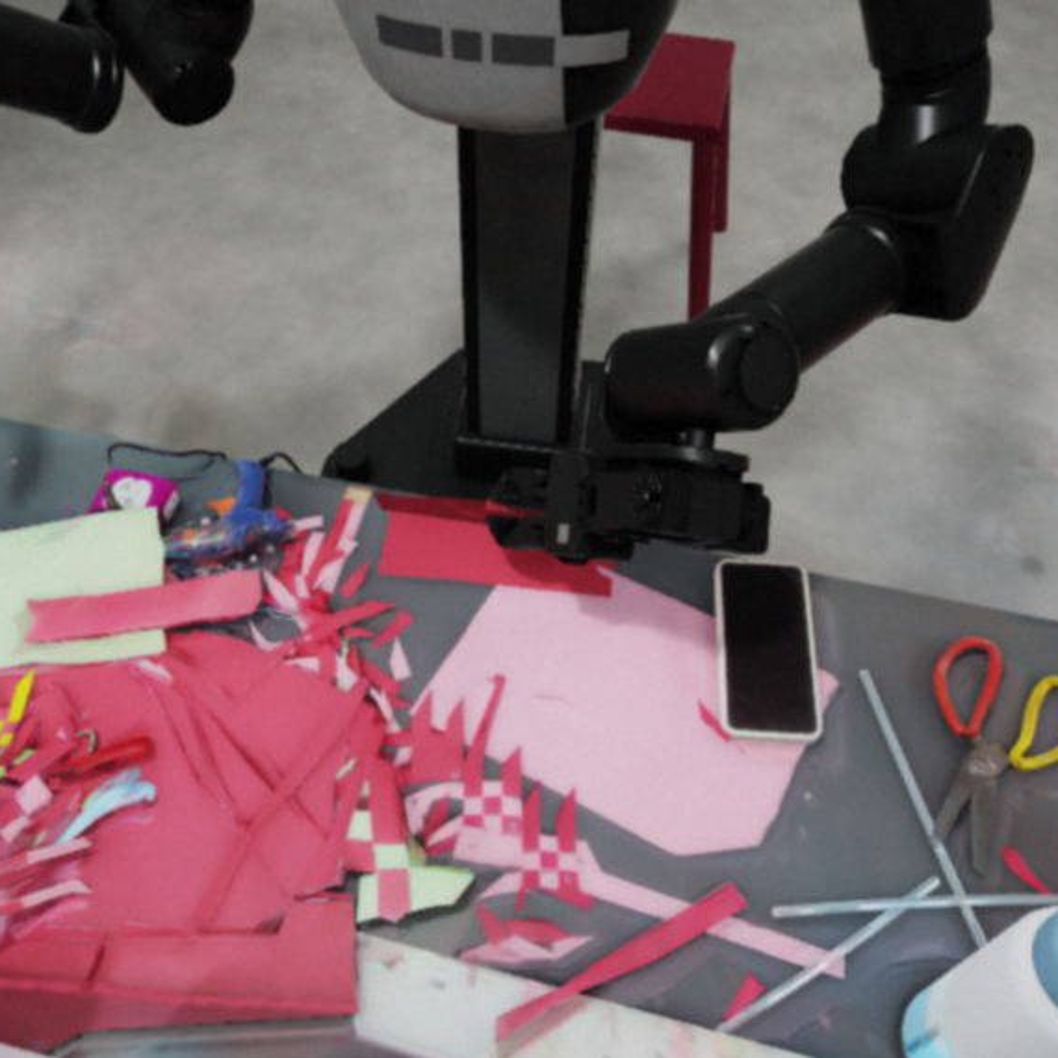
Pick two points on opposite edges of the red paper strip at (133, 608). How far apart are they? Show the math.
True span ≈ 19.5 cm
Edge pixels: (31, 623), (261, 590)
Span in pixels = sqrt((261 - 31)^2 + (623 - 590)^2) = 232 px
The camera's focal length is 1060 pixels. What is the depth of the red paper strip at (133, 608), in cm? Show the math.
Depth = focal length * true span / span in pixels = 1060 * 19.5 / 232 = 89.1 cm
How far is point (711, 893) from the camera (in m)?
0.790
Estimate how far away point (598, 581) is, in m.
0.951
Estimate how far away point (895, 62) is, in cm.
75.4
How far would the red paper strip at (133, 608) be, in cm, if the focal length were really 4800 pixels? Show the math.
Depth = focal length * true span / span in pixels = 4800 * 19.5 / 232 = 403.4 cm
